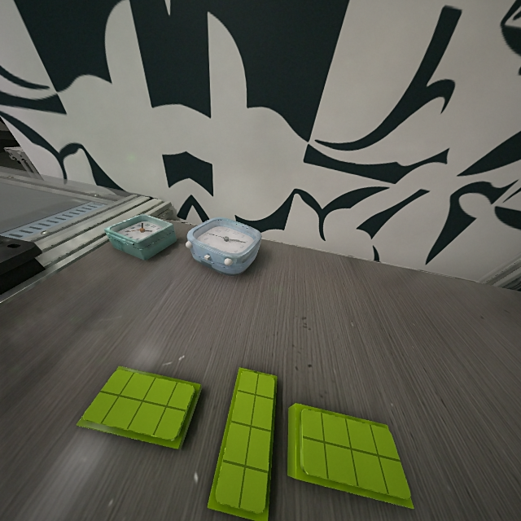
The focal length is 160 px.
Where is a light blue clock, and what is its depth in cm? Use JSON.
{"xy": [224, 242], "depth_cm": 21.3}
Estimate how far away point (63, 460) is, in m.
0.093
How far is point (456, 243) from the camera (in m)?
0.326
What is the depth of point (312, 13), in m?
0.188
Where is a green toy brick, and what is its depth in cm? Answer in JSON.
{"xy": [348, 461], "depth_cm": 9.1}
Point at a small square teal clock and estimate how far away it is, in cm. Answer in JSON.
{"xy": [157, 233], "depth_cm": 22.2}
